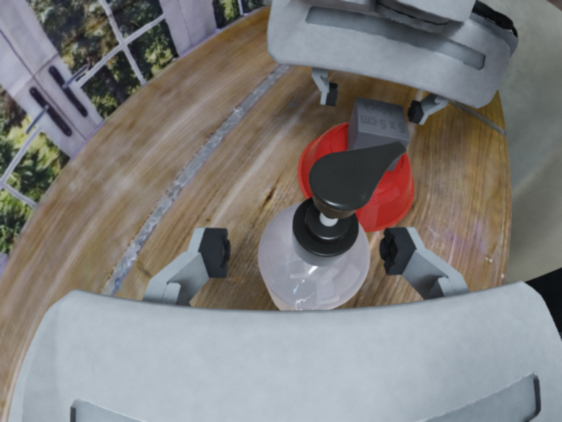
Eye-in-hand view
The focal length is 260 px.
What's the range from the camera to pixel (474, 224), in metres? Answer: 0.294 metres.
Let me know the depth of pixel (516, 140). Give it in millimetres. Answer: 534 millimetres.
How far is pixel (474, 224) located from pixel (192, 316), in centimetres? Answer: 37.9 centimetres.
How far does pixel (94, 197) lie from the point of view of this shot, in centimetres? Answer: 32.3 centimetres.
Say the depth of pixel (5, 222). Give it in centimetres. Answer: 26.3 centimetres.
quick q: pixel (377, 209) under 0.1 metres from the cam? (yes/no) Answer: No.
